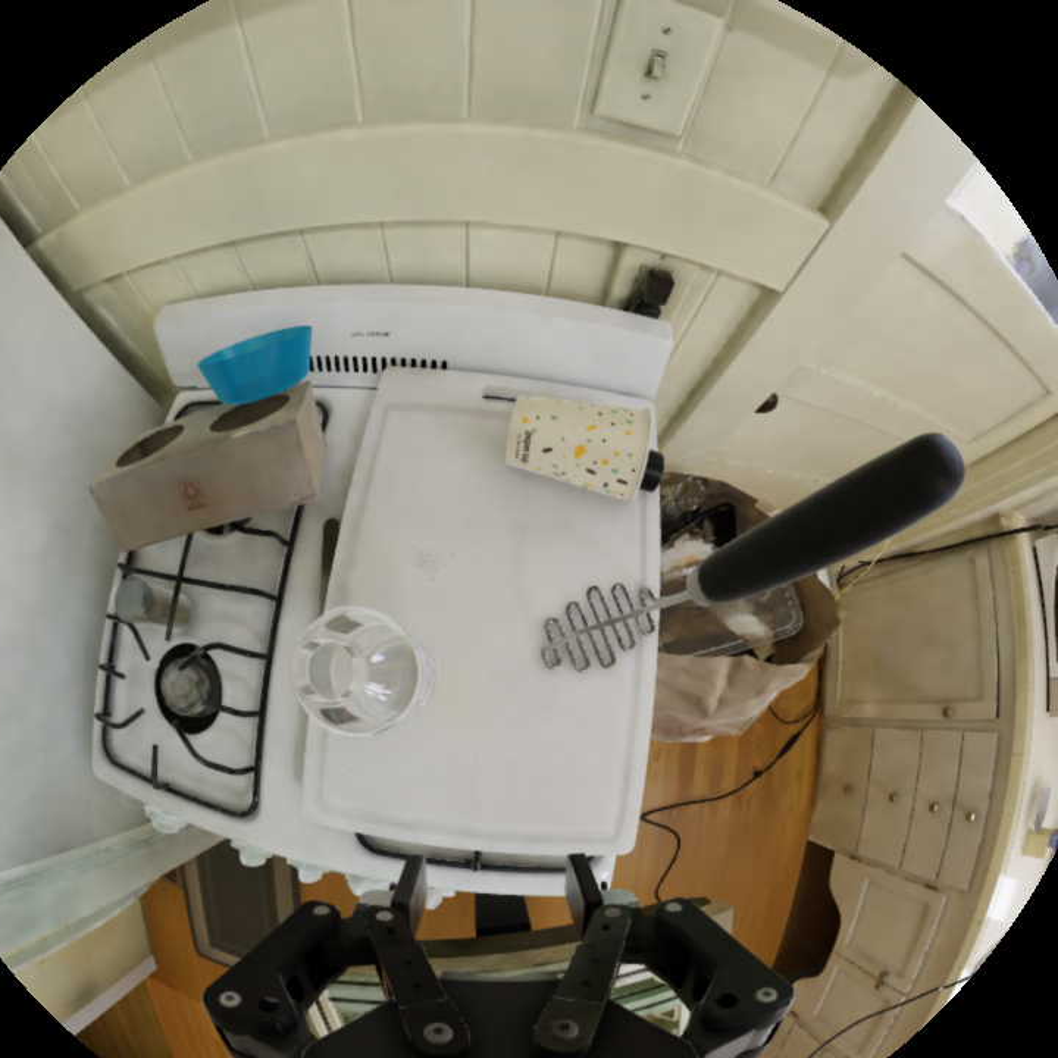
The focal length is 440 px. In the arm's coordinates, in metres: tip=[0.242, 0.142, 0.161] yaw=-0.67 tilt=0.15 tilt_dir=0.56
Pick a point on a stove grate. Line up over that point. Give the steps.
Stove grate: at (134, 717)
Where the gripper would land: (484, 776)
Offset right in the picture ≈ -0.362 m
Offset up in the picture ≈ 0.012 m
Picture right, in the arm's axes = (cos(yaw), sin(yaw)) = (cos(-0.67), sin(-0.67)) = (0.784, -0.621)
Picture up, in the arm's axes = (-sin(yaw), cos(yaw)) = (0.621, 0.784)
Move = offset right × picture right + offset up × picture up = -0.362 × (0.784, -0.621) + 0.012 × (0.621, 0.784) = (-0.276, 0.234) m
Target = tip + move = (0.242, 0.142) + (-0.276, 0.234) = (-0.034, 0.376) m
Distance to move = √((-0.276)² + 0.234²) = 0.362 m
Lined up to begin with (within 0.02 m)? 0.362 ≥ 0.02, so no
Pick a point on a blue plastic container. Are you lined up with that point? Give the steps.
Blue plastic container: at (234, 363)
Where the gripper would land: (484, 776)
Offset right in the picture ≈ -0.221 m
Offset up in the picture ≈ 0.325 m
Picture right, in the arm's axes = (cos(yaw), sin(yaw)) = (cos(-0.67), sin(-0.67)) = (0.784, -0.621)
Picture up, in the arm's axes = (-sin(yaw), cos(yaw)) = (0.621, 0.784)
Move = offset right × picture right + offset up × picture up = -0.221 × (0.784, -0.621) + 0.325 × (0.621, 0.784) = (0.029, 0.392) m
Target = tip + move = (0.242, 0.142) + (0.029, 0.392) = (0.271, 0.534) m
Distance to move = √(0.029² + 0.392²) = 0.393 m
Lined up (within 0.02 m)? 0.393 ≥ 0.02, so no
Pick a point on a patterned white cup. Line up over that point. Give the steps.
Patterned white cup: at (594, 434)
Where the gripper would land: (484, 776)
Offset right in the picture ≈ 0.081 m
Offset up in the picture ≈ 0.263 m
Picture right, in the arm's axes = (cos(yaw), sin(yaw)) = (cos(-0.67), sin(-0.67)) = (0.784, -0.621)
Picture up, in the arm's axes = (-sin(yaw), cos(yaw)) = (0.621, 0.784)
Move = offset right × picture right + offset up × picture up = 0.081 × (0.784, -0.621) + 0.263 × (0.621, 0.784) = (0.227, 0.156) m
Target = tip + move = (0.242, 0.142) + (0.227, 0.156) = (0.469, 0.298) m
Distance to move = √(0.227² + 0.156²) = 0.275 m
Lined up to begin with (within 0.02 m)? 0.275 ≥ 0.02, so no
